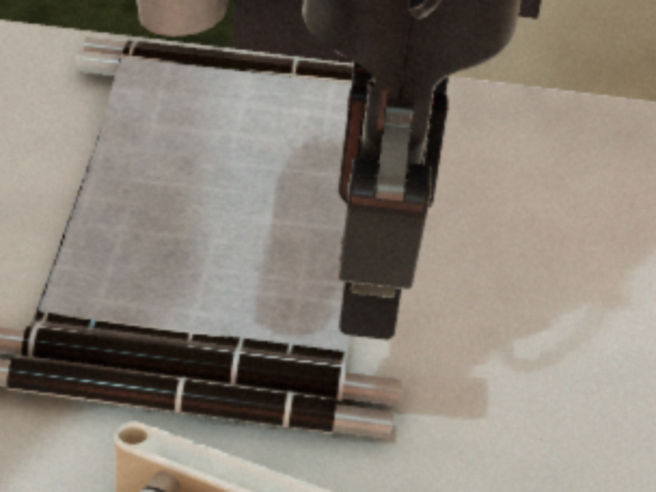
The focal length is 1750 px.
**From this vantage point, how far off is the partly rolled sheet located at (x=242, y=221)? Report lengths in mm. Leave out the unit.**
807

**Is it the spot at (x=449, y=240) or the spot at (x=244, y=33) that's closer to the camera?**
spot at (x=449, y=240)

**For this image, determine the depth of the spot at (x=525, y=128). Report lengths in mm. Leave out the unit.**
904

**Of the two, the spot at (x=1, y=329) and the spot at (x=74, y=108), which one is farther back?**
spot at (x=74, y=108)

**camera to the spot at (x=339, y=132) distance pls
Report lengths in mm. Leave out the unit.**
865

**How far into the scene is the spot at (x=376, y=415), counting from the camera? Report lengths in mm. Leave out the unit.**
698

